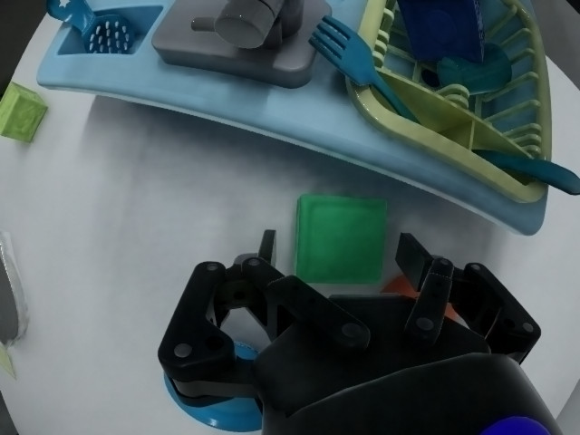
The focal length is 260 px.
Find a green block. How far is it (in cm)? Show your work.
Position in the image: (323, 239)
Opposite edges: (337, 283), (342, 196)
Size in pixels = sqrt((342 - 337)^2 + (283 - 196)^2) = 87 px
Physical size: about 5.3 cm
Distance = focal length * physical size / size in pixels = 260 * 5.3 / 87 = 15.8 cm
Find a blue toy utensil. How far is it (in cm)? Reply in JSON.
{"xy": [522, 163], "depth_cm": 10.5}
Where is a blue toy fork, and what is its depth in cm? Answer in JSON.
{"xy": [359, 64], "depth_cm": 9.3}
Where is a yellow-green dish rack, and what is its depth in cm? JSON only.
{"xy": [447, 130], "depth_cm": 13.0}
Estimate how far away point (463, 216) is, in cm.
20.7
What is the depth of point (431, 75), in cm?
16.6
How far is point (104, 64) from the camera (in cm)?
10.8
